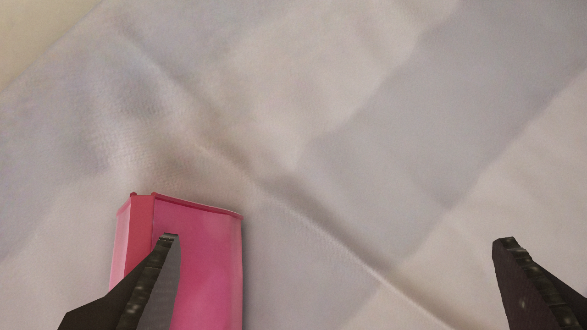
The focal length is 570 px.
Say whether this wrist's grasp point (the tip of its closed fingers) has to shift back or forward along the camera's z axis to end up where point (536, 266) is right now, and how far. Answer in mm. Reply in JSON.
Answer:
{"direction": "back", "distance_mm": 27}

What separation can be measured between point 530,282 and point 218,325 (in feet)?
0.379

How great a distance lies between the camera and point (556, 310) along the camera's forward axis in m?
0.097

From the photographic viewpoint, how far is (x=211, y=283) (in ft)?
0.624

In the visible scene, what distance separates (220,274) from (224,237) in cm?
1.3

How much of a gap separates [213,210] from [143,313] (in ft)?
0.325

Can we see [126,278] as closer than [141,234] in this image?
Yes

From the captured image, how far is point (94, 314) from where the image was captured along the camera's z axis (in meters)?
0.099

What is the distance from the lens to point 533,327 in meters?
0.105

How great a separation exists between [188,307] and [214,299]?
1.6 centimetres

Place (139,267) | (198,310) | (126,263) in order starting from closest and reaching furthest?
(139,267), (126,263), (198,310)

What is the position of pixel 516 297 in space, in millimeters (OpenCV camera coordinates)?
(45, 27, 113)

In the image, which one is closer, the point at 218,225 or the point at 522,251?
the point at 522,251

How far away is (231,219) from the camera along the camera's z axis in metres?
0.210

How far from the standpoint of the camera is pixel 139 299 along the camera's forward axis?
10.0 cm

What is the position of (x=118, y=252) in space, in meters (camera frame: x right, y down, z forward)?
(-0.058, 0.029, 0.189)

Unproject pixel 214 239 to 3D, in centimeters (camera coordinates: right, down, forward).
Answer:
(-2.7, 2.6, 19.6)

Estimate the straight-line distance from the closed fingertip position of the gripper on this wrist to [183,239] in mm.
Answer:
61

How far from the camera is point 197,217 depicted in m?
0.188

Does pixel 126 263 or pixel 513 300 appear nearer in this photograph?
pixel 513 300

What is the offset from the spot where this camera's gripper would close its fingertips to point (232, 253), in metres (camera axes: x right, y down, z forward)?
(-0.032, 0.015, 0.070)

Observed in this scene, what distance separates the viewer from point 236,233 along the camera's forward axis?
215mm

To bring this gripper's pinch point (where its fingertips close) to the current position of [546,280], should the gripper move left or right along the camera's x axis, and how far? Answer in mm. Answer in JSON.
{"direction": "right", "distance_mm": 38}

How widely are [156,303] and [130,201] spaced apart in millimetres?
72

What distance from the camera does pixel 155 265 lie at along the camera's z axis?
111 mm

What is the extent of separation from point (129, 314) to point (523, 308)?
0.074 meters

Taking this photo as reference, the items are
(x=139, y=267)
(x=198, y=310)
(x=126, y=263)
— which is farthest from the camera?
(x=198, y=310)
